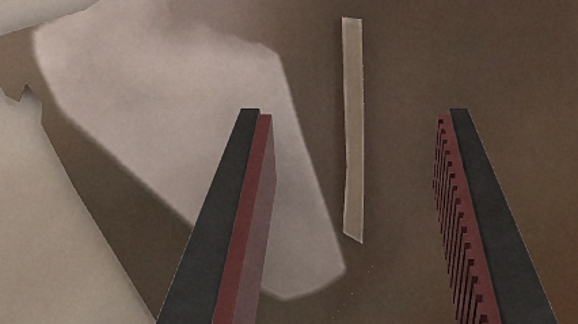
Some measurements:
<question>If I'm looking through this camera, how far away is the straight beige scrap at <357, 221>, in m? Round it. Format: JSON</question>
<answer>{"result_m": 0.21}</answer>
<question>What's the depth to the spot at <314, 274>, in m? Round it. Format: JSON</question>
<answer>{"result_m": 0.23}</answer>
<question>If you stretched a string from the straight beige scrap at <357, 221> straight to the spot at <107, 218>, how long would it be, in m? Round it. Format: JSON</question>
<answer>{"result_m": 0.08}</answer>
